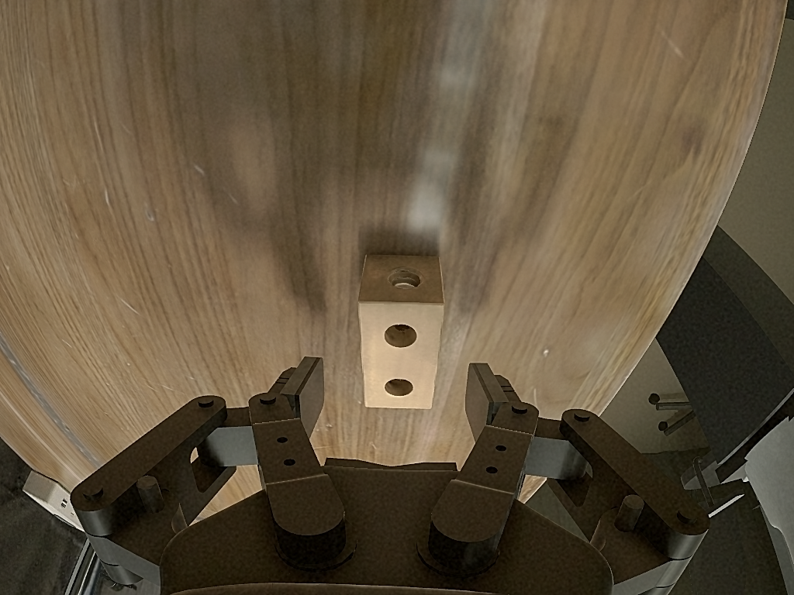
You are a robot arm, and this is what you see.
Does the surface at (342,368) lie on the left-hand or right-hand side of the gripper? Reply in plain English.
My answer: left.
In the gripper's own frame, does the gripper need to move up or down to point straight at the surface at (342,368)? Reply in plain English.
The gripper should go down.
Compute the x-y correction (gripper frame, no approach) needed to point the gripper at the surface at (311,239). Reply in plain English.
Go 0.033 meters left and 0.057 meters up.
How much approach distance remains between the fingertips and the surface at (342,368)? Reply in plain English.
It's 0.044 meters.
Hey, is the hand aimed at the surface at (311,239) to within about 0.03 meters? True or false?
false
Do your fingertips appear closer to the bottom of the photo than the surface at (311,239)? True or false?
True.
